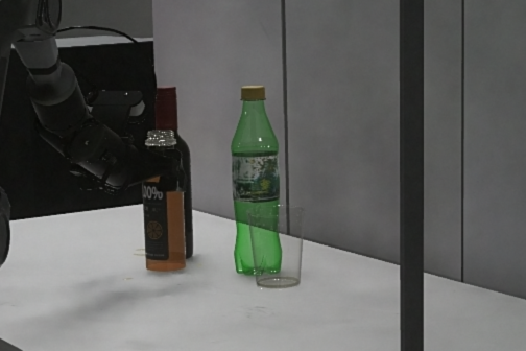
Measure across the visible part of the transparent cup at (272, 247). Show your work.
True size ~ 6.3 cm
Edge pixels: (251, 247), (302, 247)
Size in the image = 302 - 251 = 51 px
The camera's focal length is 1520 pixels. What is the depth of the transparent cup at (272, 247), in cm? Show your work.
Distance = focal length * true size / size in the image = 1520 * 6.3 / 51 = 187.8 cm
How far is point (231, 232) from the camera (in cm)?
227.5
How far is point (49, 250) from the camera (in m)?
2.193
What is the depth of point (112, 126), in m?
1.882
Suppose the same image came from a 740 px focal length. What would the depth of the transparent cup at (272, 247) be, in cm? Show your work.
Distance = focal length * true size / size in the image = 740 * 6.3 / 51 = 91.4 cm
